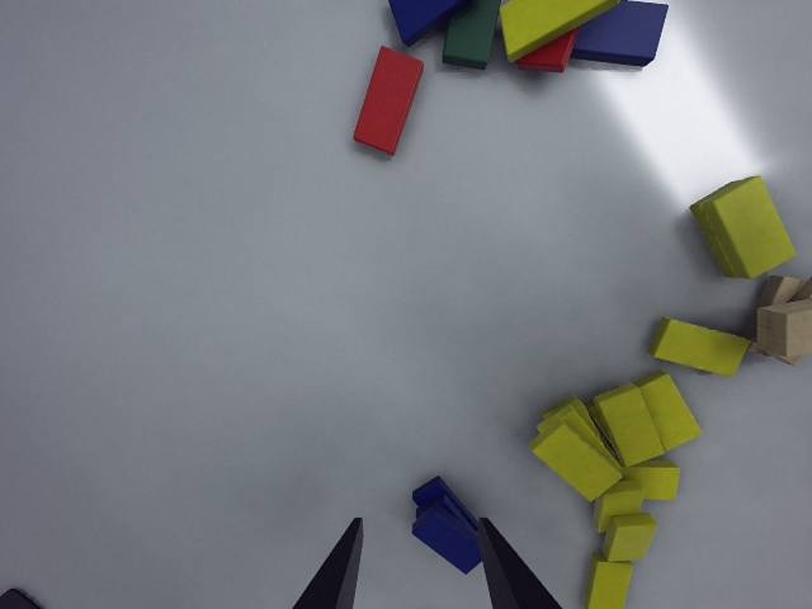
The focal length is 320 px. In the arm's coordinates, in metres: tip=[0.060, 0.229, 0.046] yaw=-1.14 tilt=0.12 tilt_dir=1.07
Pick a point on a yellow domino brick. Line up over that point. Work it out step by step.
Yellow domino brick: at (624, 423)
Spot straight below the gripper: (424, 399)
Error right in the image ≈ 0.106 m
Error up in the image ≈ -0.002 m
Image right, in the arm's axes = (cos(yaw), sin(yaw)) = (cos(-1.14), sin(-1.14)) = (0.418, -0.909)
Image up, in the arm's axes = (-sin(yaw), cos(yaw)) = (0.909, 0.418)
Move = error right × image right + error up × image up = 0.106 × (0.418, -0.909) + (-0.002) × (0.909, 0.418) = (0.042, -0.097) m
Target = tip + move = (0.060, 0.229) + (0.042, -0.097) = (0.102, 0.132) m
Distance to move = √(0.042² + (-0.097)²) = 0.106 m
Lined up before moving (within 0.02 m)? 0.106 ≥ 0.02, so no
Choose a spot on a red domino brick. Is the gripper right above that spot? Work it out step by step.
Red domino brick: at (387, 76)
Spot straight below the gripper: (424, 399)
Error right in the image ≈ -0.019 m
Error up in the image ≈ 0.167 m
Image right, in the arm's axes = (cos(yaw), sin(yaw)) = (cos(-1.14), sin(-1.14)) = (0.418, -0.909)
Image up, in the arm's axes = (-sin(yaw), cos(yaw)) = (0.909, 0.418)
Move = error right × image right + error up × image up = -0.019 × (0.418, -0.909) + 0.167 × (0.909, 0.418) = (0.144, 0.087) m
Target = tip + move = (0.060, 0.229) + (0.144, 0.087) = (0.204, 0.316) m
Distance to move = √(0.144² + 0.087²) = 0.168 m
Lined up (within 0.02 m)? 0.168 ≥ 0.02, so no
